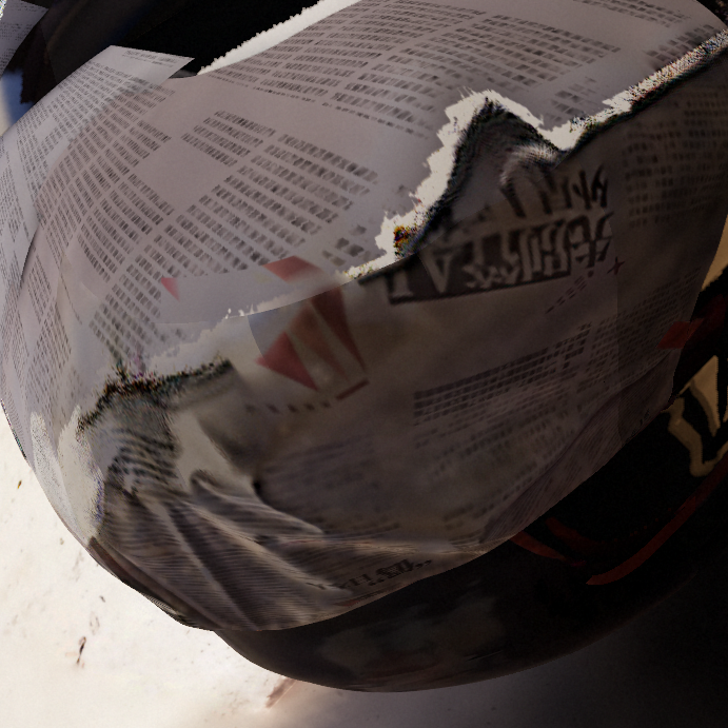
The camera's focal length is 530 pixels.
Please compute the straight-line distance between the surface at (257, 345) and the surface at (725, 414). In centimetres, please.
43.8 centimetres

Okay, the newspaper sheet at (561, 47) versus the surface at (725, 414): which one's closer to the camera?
The newspaper sheet at (561, 47)

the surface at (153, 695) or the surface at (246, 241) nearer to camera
The surface at (246, 241)

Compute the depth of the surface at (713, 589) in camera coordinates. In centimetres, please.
88.1 centimetres

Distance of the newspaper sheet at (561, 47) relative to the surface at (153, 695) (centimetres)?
160.8 centimetres

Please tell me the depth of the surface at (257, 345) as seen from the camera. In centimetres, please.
16.3 centimetres

